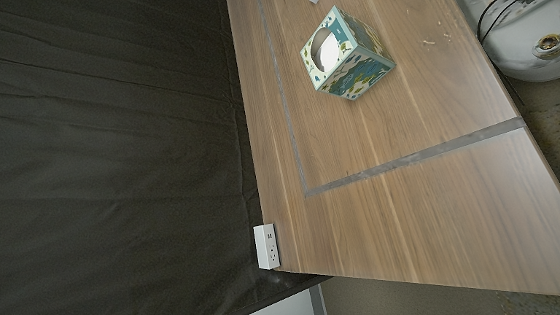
So how far is the tissue box @ (356, 47) from point (448, 294)? (Unit: inches) -> Around 51.9in, point to point.
So how far is point (69, 157) from the white power outlet box @ (270, 250)? (Unit: inches) -> Around 24.9in, point to point.
So how far is point (399, 250) from point (137, 46)? (Unit: inches) -> Around 40.5in, point to point.
So how far is point (502, 79) from point (25, 79)? (Unit: inches) -> Around 66.2in, point to point.
Along the optical axis, what's the offset from the tissue box @ (356, 47) to the white power outlet box @ (270, 250)? (Unit: inches) -> The white power outlet box @ (270, 250) is 14.6in farther back.
Is point (502, 79) or point (25, 79) the nearer one? -> Point (25, 79) is nearer.
Which of these is closer to the viewer: point (448, 294) or point (137, 46)? -> I'd say point (137, 46).
